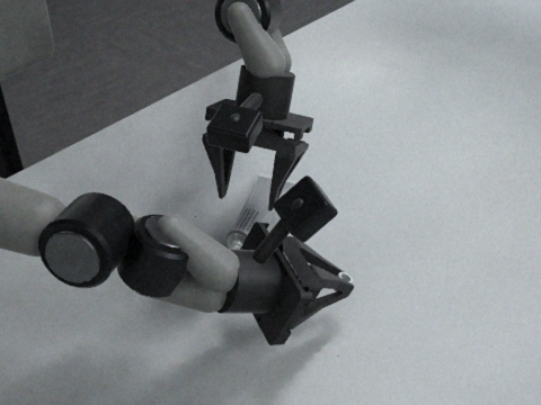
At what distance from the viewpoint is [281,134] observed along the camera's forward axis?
0.781 metres

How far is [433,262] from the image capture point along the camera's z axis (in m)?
0.809

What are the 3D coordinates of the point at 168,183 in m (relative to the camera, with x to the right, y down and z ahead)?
(-0.125, -0.023, 0.894)

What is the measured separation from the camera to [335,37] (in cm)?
115.8

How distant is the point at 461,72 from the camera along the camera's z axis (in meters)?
1.094

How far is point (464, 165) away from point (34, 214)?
56.0 centimetres

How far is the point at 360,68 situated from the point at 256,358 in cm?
54.4

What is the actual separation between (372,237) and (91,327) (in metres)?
0.324

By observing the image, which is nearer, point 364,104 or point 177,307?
point 177,307

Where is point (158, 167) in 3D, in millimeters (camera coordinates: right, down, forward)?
(-140, -44, 917)

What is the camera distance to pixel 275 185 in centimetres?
76.0

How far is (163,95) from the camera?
246.4 cm

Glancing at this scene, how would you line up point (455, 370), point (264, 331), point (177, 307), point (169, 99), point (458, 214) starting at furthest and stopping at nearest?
1. point (169, 99)
2. point (458, 214)
3. point (177, 307)
4. point (455, 370)
5. point (264, 331)

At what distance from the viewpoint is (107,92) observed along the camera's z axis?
8.089ft

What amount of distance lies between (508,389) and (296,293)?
0.777ft

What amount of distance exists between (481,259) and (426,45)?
45.8cm

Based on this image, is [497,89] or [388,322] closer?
[388,322]

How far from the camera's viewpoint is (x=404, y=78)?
1079 mm

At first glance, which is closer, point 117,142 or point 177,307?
point 177,307

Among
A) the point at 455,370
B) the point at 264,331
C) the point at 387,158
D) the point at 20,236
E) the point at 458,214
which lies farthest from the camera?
the point at 387,158

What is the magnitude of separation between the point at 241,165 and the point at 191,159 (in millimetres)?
66

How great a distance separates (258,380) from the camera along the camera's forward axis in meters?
0.693

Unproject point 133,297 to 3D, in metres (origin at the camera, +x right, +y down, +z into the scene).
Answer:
(-0.143, 0.099, 0.763)
